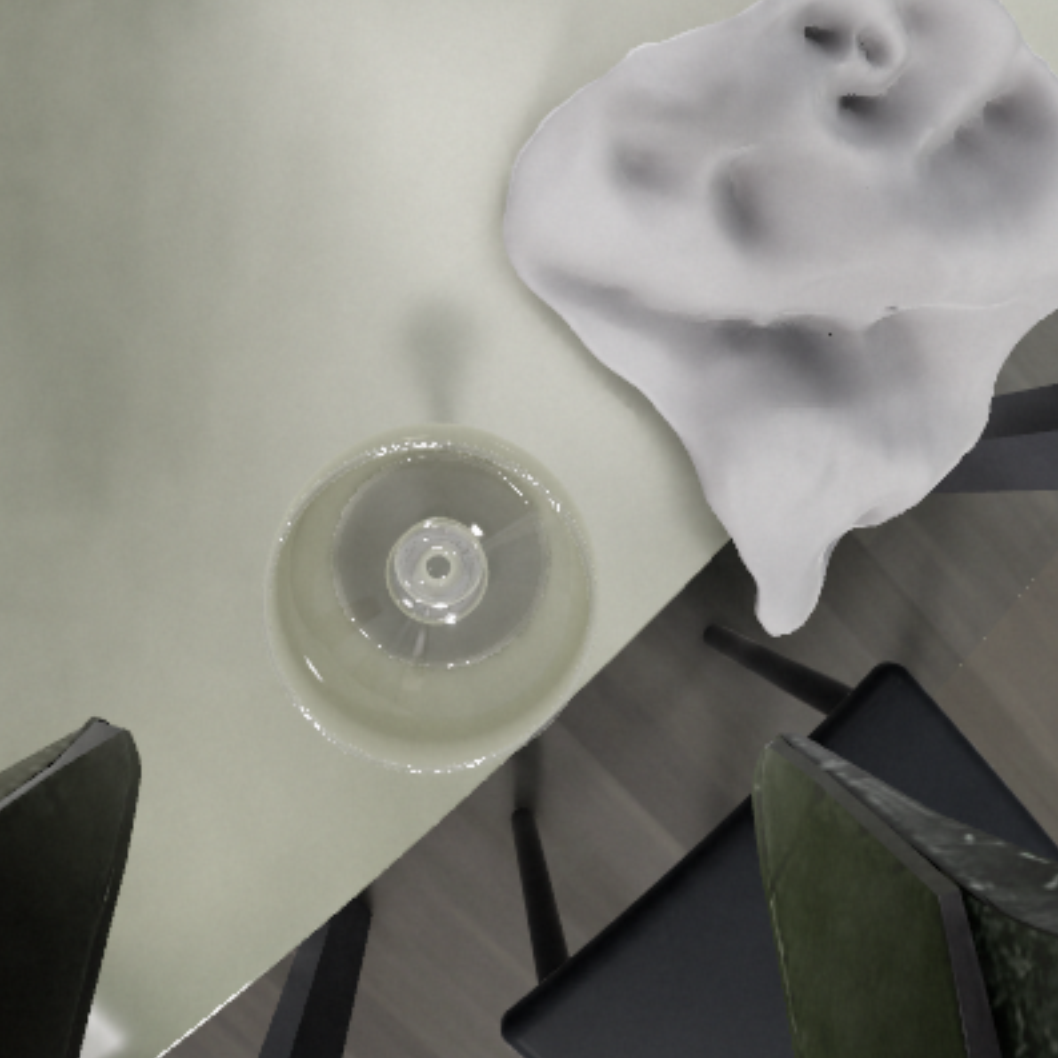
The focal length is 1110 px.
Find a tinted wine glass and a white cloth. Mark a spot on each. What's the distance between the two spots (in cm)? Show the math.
Tinted wine glass: pixel (489, 592), depth: about 23.4 cm
White cloth: pixel (838, 366), depth: about 27.0 cm
Offset in the image plane: about 10.8 cm
Depth offset = 27.0 - 23.4 = 3.6 cm
Straight-line distance = sqrt(offset in the image plane^2 + depth offset^2) = sqrt(10.8^2 + 3.6^2) = 11.4 cm
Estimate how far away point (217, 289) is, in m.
0.29
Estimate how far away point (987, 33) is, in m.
0.21
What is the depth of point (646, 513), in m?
0.28
